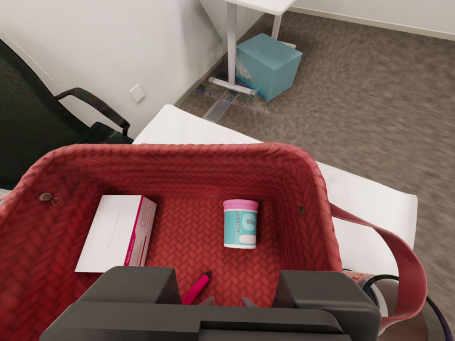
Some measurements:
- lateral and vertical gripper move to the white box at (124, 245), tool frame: Left by 170 millimetres, down by 40 millimetres.
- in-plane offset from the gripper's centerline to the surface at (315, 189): Right by 101 millimetres, up by 72 millimetres.
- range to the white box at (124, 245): 260 millimetres.
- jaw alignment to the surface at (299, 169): Right by 92 millimetres, up by 91 millimetres.
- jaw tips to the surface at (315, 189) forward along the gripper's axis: 74 millimetres.
